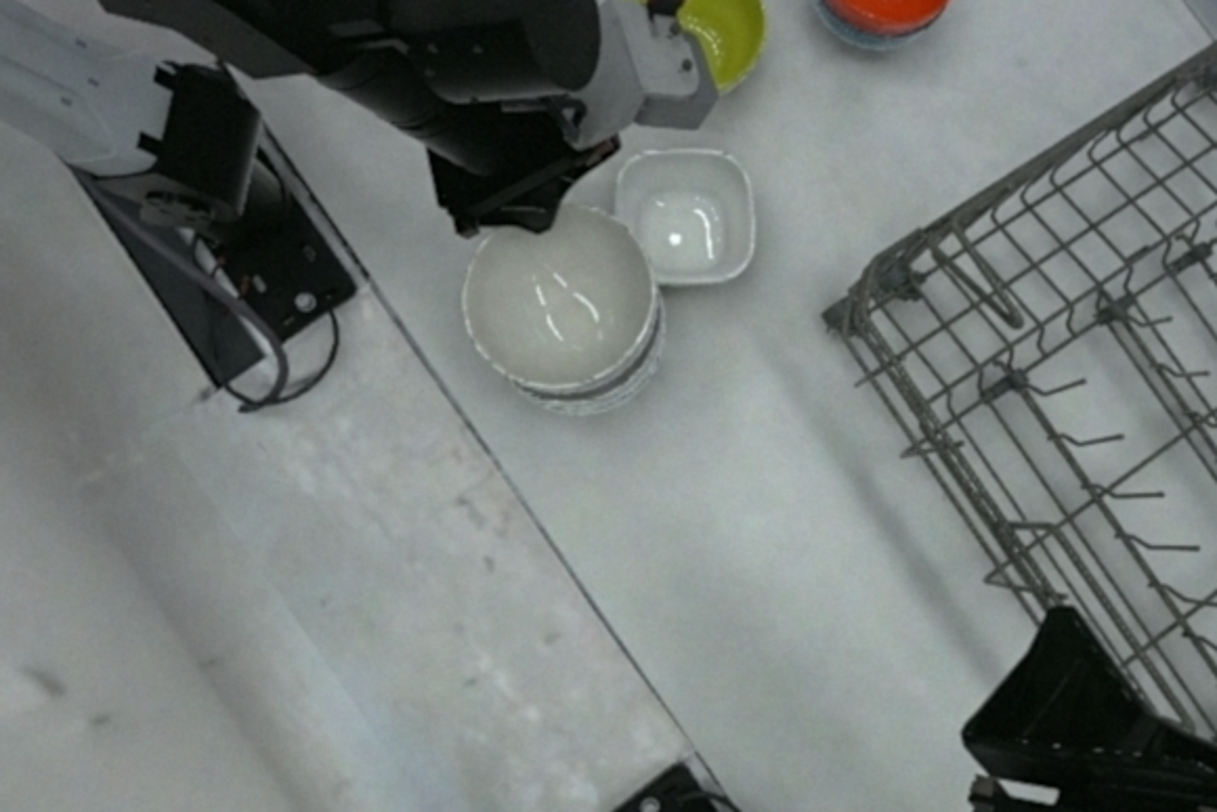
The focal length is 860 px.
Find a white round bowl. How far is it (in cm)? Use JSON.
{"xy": [552, 328], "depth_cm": 57.6}
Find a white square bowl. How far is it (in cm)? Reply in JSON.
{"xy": [689, 187], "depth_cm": 66.6}
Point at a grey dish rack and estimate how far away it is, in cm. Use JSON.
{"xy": [1207, 78], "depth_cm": 70.7}
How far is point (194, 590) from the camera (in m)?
0.59
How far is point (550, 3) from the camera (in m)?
0.32
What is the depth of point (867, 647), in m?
0.65
